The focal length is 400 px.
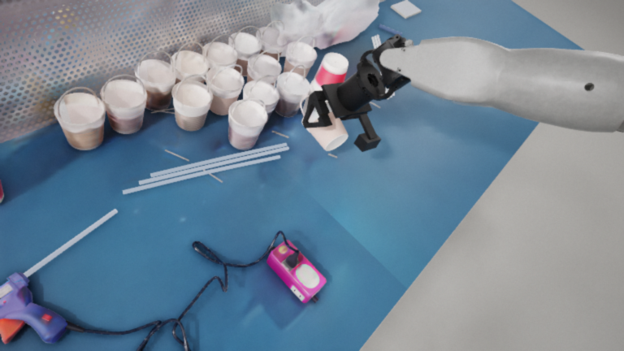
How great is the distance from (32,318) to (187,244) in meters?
0.219

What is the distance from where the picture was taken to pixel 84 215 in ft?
2.048

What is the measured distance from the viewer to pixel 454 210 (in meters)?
0.883

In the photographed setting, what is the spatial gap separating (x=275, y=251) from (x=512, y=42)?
4.492 feet

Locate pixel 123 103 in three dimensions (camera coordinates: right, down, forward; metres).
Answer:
(-0.356, -0.136, 0.749)

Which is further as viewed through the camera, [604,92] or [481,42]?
[481,42]

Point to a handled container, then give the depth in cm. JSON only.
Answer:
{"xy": [188, 112], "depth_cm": 73.8}

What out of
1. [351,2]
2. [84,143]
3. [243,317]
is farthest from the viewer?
[351,2]

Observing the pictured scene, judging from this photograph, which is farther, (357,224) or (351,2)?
(351,2)

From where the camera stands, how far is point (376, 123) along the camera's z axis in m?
0.984

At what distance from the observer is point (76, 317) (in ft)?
1.765

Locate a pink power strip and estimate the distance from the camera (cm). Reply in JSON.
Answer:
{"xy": [311, 283], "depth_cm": 63.2}

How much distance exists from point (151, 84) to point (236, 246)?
13.29 inches

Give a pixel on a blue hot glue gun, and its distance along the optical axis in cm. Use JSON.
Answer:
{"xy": [22, 306], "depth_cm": 50.8}

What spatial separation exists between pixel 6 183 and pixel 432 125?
0.914 m

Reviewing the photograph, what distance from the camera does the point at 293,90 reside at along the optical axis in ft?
2.978

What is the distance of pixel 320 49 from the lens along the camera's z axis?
3.615 feet

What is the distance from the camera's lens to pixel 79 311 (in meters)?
0.543

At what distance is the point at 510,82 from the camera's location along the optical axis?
547 millimetres

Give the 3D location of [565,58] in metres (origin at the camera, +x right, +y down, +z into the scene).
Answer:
(0.332, -0.153, 0.521)
